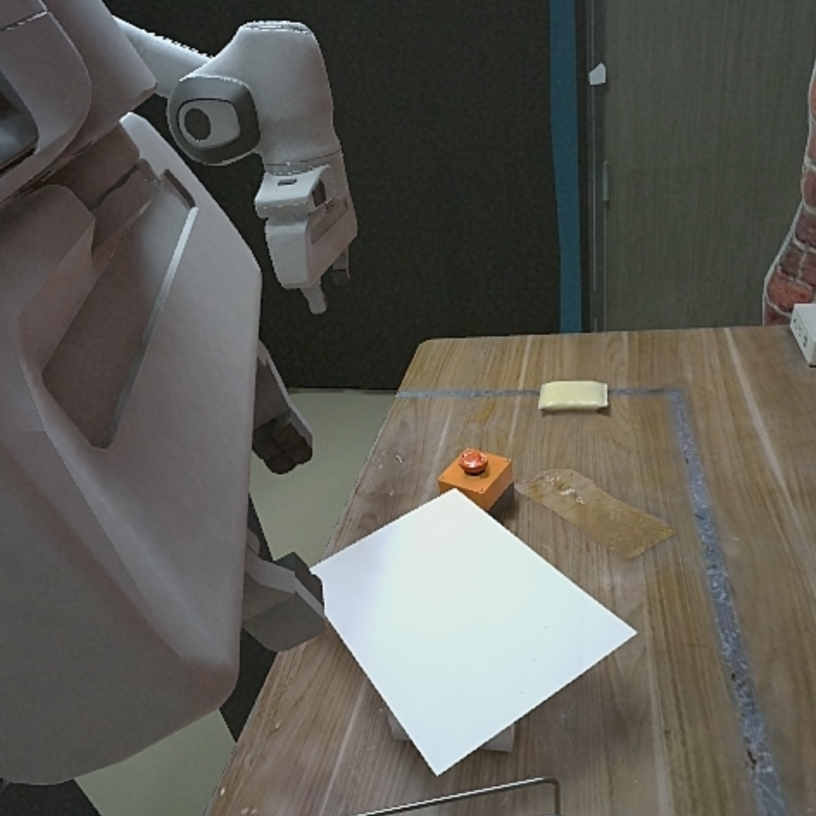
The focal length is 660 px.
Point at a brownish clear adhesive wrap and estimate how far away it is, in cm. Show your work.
Pixel: (575, 489)
Opposite edges: (534, 476), (653, 546)
Apparent span = sqrt((653 - 534)**2 + (546 - 476)**2) = 138 px
True span ~ 18.8 cm
Depth = focal length * true span / apparent span = 660 * 18.8 / 138 = 89.9 cm
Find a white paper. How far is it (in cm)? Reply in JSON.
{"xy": [458, 668], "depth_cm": 59.0}
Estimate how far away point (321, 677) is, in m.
0.71
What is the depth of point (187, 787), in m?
1.55
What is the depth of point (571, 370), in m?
1.16
